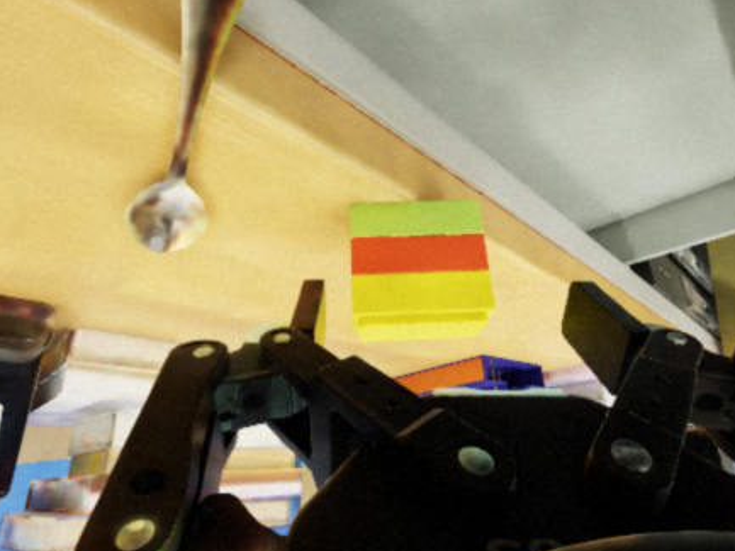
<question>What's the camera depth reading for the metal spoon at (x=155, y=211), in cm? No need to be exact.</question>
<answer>22 centimeters</answer>
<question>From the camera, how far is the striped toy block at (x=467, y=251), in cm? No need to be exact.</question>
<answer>21 centimeters</answer>
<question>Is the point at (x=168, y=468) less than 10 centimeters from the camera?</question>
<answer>Yes</answer>
